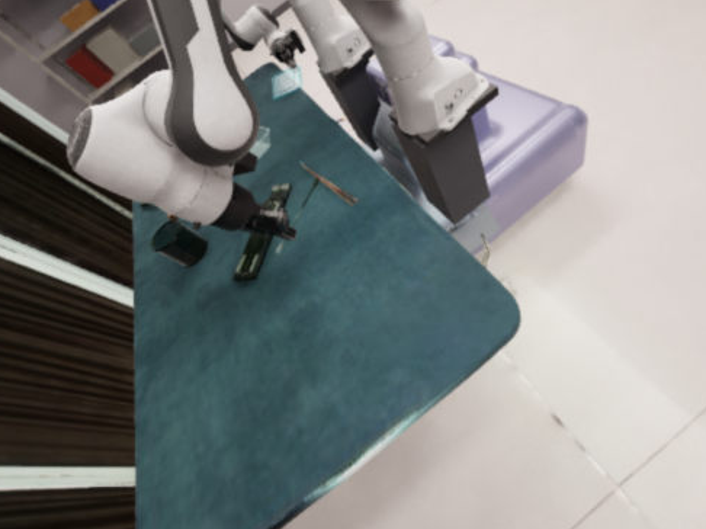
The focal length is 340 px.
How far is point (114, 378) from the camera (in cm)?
109.8
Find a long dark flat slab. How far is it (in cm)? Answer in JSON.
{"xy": [252, 265], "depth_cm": 76.8}
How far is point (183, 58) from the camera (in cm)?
33.7
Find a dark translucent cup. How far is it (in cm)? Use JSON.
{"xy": [172, 234], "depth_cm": 88.7}
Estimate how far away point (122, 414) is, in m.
1.046
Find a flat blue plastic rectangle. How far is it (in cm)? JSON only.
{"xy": [285, 87], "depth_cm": 120.2}
